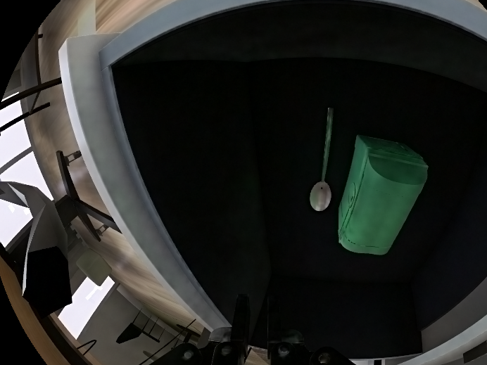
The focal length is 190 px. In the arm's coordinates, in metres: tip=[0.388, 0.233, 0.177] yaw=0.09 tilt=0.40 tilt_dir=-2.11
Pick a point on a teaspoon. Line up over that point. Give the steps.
Teaspoon: pixel (322, 200)
Where the gripper would land: (299, 165)
Offset right in the picture ≈ 0.042 m
Offset up in the picture ≈ -0.053 m
Picture right, in the arm's axes = (cos(yaw), sin(yaw)) = (cos(0.09), sin(0.09)) = (0.996, 0.090)
Picture up, in the arm's axes = (-sin(yaw), cos(yaw)) = (-0.090, 0.996)
Move = offset right × picture right + offset up × picture up = 0.042 × (0.996, 0.090) + (-0.053) × (-0.090, 0.996) = (0.047, -0.049) m
Goal = tip + move = (0.388, 0.233) + (0.047, -0.049) = (0.435, 0.184) m
Distance to move = √(0.047² + (-0.049)²) = 0.068 m
Lined up already (within 0.02 m)? 0.068 ≥ 0.02, so no
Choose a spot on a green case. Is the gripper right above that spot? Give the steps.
Green case: pixel (381, 184)
Where the gripper would land: (299, 165)
Offset right in the picture ≈ 0.089 m
Offset up in the picture ≈ 0.040 m, ignoring height (the point only appears below the landing spot because of the viewpoint)
Picture right, in the arm's axes = (cos(yaw), sin(yaw)) = (cos(0.09), sin(0.09)) = (0.996, 0.090)
Picture up, in the arm's axes = (-sin(yaw), cos(yaw)) = (-0.090, 0.996)
Move = offset right × picture right + offset up × picture up = 0.089 × (0.996, 0.090) + 0.040 × (-0.090, 0.996) = (0.085, 0.048) m
Goal = tip + move = (0.388, 0.233) + (0.085, 0.048) = (0.473, 0.281) m
Distance to move = √(0.085² + 0.048²) = 0.098 m
Lined up (within 0.02 m)? 0.098 ≥ 0.02, so no
